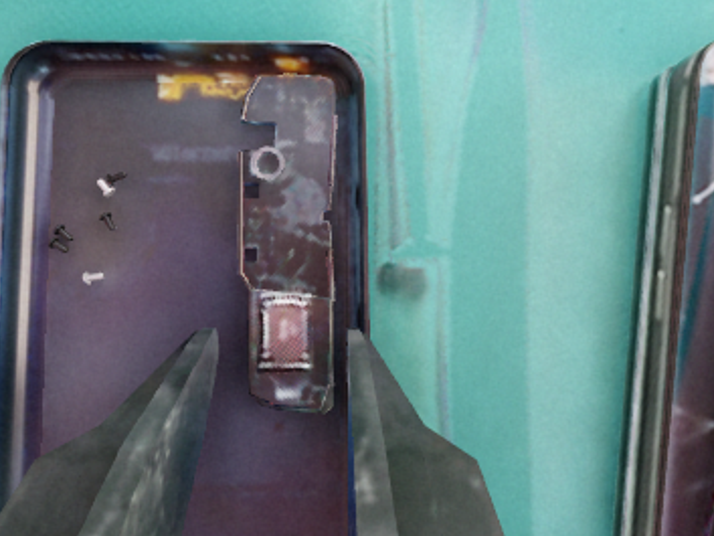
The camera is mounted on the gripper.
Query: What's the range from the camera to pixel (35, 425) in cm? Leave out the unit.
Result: 8.7
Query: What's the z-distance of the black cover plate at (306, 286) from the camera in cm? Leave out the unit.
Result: 9.1
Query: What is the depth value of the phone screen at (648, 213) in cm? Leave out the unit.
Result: 9.8
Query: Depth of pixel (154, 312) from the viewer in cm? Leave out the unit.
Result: 9.0
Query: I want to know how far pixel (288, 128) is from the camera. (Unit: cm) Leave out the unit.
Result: 9.0
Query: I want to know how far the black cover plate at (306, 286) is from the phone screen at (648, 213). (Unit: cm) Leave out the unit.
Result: 7.6
